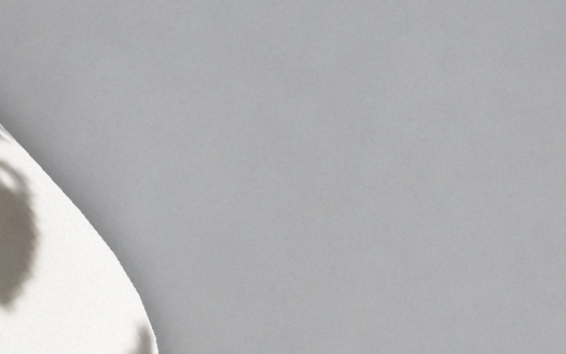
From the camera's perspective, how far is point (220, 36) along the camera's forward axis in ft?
1.298

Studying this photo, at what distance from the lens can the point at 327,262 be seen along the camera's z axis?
38.3cm

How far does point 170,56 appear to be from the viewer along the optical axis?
393 millimetres

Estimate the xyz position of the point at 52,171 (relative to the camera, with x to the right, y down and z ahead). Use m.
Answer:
(-0.032, -0.001, 0.382)

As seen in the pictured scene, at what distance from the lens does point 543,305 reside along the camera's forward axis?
15.20 inches

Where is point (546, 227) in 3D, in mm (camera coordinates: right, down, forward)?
(37, 7, 391)

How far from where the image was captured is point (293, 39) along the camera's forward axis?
397 mm

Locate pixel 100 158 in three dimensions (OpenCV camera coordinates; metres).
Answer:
(-0.025, -0.003, 0.384)

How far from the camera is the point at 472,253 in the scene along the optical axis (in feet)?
1.272

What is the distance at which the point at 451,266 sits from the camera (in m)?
0.386

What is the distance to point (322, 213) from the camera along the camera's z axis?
38.6 centimetres

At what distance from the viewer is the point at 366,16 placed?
401 millimetres
